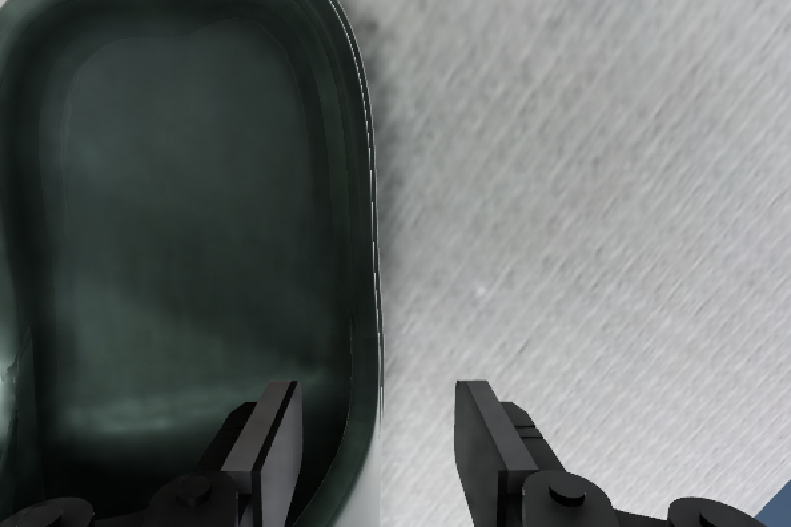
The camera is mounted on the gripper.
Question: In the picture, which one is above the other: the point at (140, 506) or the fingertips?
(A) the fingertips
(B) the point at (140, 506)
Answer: (A) the fingertips

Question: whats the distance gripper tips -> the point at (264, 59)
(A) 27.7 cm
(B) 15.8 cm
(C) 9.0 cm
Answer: (C) 9.0 cm

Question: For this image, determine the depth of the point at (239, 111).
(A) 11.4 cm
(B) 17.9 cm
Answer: (A) 11.4 cm

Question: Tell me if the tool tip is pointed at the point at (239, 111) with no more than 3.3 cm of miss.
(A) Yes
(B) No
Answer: (B) No

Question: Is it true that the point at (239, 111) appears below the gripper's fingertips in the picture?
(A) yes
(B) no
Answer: (B) no

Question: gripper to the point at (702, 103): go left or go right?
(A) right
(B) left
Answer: (A) right

